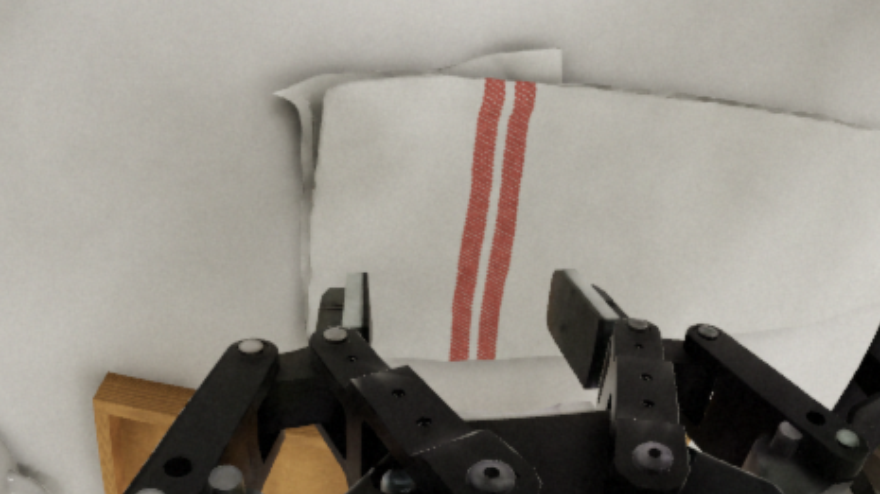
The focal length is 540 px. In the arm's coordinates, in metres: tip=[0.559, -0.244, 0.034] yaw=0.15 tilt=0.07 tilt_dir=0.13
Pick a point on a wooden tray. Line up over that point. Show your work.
Wooden tray: at (146, 407)
Spot straight below the gripper: (420, 219)
Error right in the image ≈ -0.134 m
Error up in the image ≈ -0.091 m
Image right, in the arm's axes = (cos(yaw), sin(yaw)) = (cos(0.15), sin(0.15)) = (0.989, 0.149)
Image up, in the arm's axes = (-sin(yaw), cos(yaw)) = (-0.149, 0.989)
Move = error right × image right + error up × image up = -0.134 × (0.989, 0.149) + (-0.091) × (-0.149, 0.989) = (-0.119, -0.110) m
New position = tip + move = (0.559, -0.244) + (-0.119, -0.110) = (0.440, -0.354) m
Distance to move = √((-0.119)² + (-0.110)²) = 0.162 m
Lined up to begin with (within 0.02 m)? 0.162 ≥ 0.02, so no
